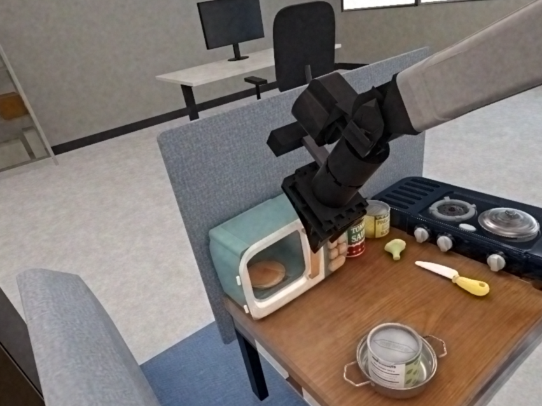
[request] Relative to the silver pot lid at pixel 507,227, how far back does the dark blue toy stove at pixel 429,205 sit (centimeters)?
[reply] 14.1
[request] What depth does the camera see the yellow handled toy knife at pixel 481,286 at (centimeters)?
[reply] 58.4
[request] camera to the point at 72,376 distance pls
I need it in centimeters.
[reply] 42.9
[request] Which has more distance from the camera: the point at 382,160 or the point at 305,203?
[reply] point at 305,203
